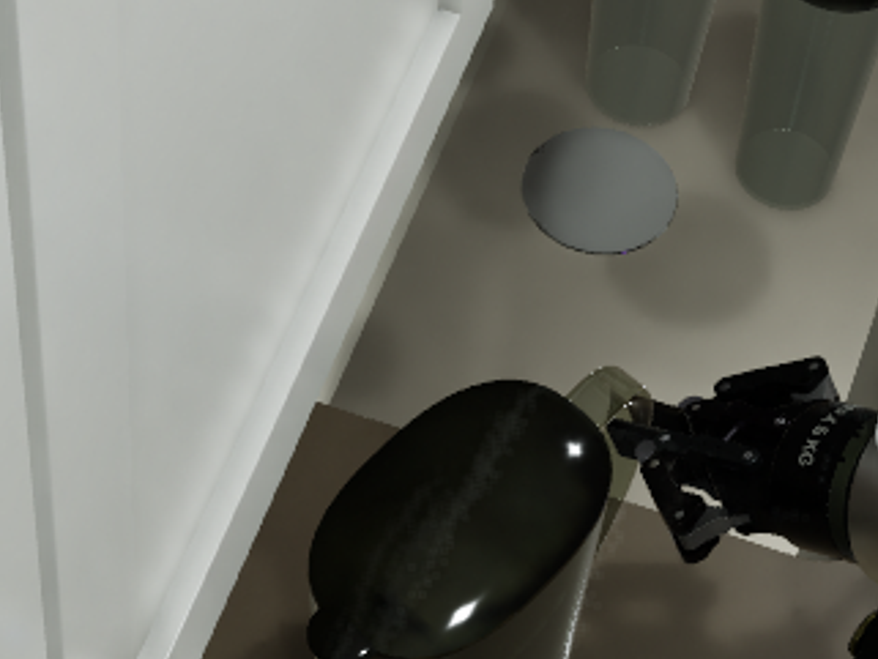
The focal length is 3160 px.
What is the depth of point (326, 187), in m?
1.21
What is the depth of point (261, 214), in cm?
110.5
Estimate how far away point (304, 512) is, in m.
1.76
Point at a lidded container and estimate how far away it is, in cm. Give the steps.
Position in the image: (810, 58)
Edge pixels: (754, 28), (874, 62)
Apparent span = √((874 - 754)² + (62 - 28)²) = 125 px
Real span ≈ 8.3 cm
Depth = focal length × real span / apparent span = 3160 × 8.3 / 125 = 209.8 cm
